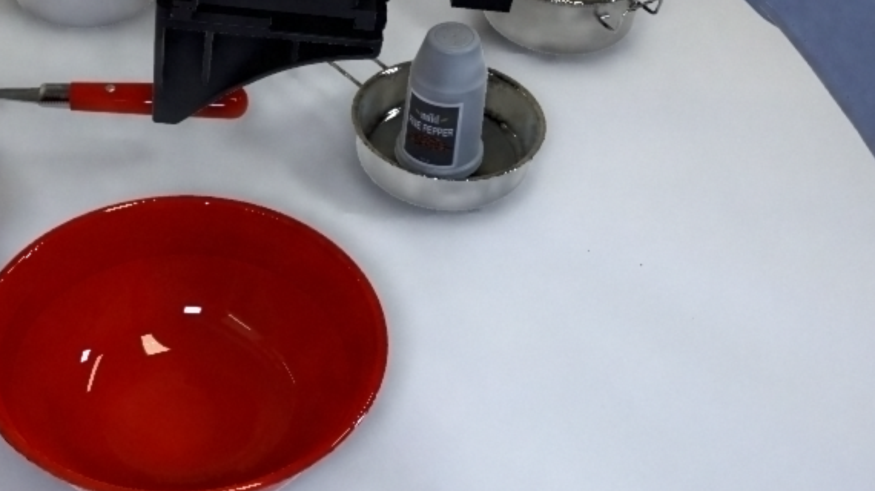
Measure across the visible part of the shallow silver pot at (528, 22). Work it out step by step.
Actual span ≈ 8.2 cm
Edge pixels: (488, 20), (633, 23)
Apparent span = √((633 − 488)² + (23 − 20)²) = 145 px
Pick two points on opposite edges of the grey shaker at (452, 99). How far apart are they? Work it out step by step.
Actual span ≈ 4.0 cm
Edge pixels: (407, 91), (485, 106)
Apparent span = √((485 − 407)² + (106 − 91)²) = 79 px
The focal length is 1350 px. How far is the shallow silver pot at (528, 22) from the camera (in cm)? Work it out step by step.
Distance = focal length × actual span / apparent span = 1350 × 8.2 / 145 = 76.3 cm
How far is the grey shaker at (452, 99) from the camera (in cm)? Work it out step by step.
Distance = focal length × actual span / apparent span = 1350 × 4.0 / 79 = 68.4 cm
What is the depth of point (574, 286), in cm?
64.2
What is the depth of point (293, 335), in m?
0.587
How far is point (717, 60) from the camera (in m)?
0.768
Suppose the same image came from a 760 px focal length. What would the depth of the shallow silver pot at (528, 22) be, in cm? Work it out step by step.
Distance = focal length × actual span / apparent span = 760 × 8.2 / 145 = 43.0 cm
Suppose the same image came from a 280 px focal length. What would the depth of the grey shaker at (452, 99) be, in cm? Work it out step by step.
Distance = focal length × actual span / apparent span = 280 × 4.0 / 79 = 14.2 cm
